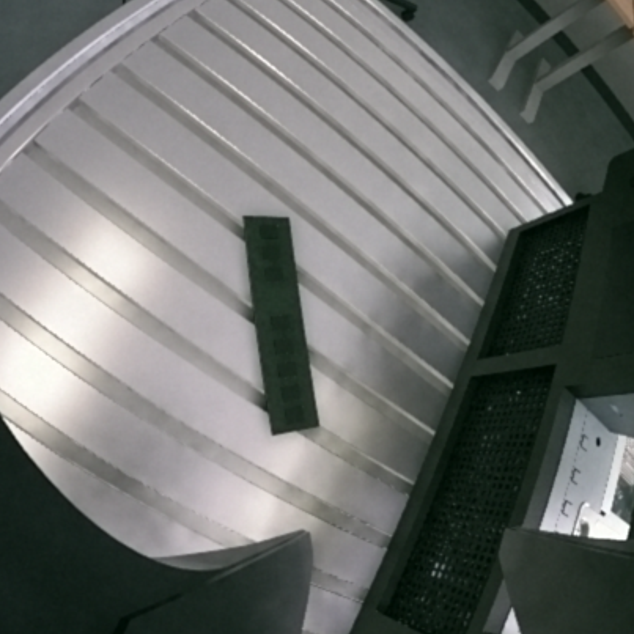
end effector tip to the green memory module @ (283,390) distance:
16.8 cm.
point (205,342) lateral side relative to the gripper:
Left.
point (419,601) side relative to gripper (left/right):
Right.
required vertical fingertip shift to point (419,601), wrist frame:
Down: 14.9 cm.
range to point (252,406) from gripper tips:
16.7 cm.
